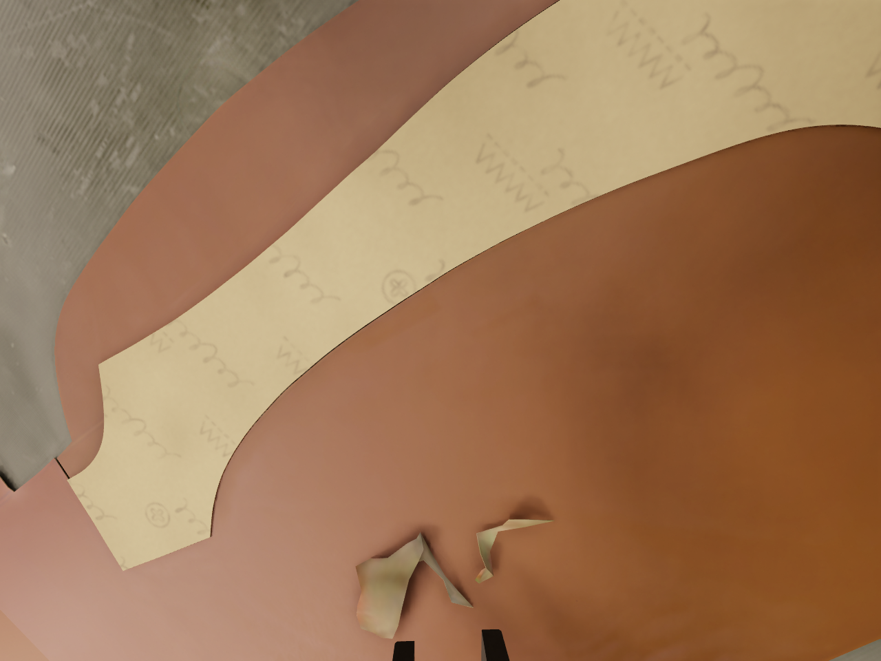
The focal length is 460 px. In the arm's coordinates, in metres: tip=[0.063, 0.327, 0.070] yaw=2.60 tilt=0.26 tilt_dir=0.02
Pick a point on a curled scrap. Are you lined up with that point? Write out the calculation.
Curled scrap: at (383, 612)
Going straight down, the gripper lands at: (472, 528)
Gap right in the image ≈ -0.048 m
Gap up in the image ≈ -0.051 m
Image right, in the arm's axes = (cos(yaw), sin(yaw)) = (cos(2.60), sin(2.60)) = (-0.857, 0.516)
Image up, in the arm's axes = (-sin(yaw), cos(yaw)) = (-0.516, -0.857)
Move = gap right * image right + gap up * image up = -0.048 * (-0.857, 0.516) + (-0.051) * (-0.516, -0.857) = (0.067, 0.019) m
Target = tip + move = (0.063, 0.327) + (0.067, 0.019) = (0.130, 0.346) m
Distance to move = sqrt(0.067^2 + 0.019^2) = 0.070 m
Lined up (within 0.02 m)? 0.070 >= 0.02, so no
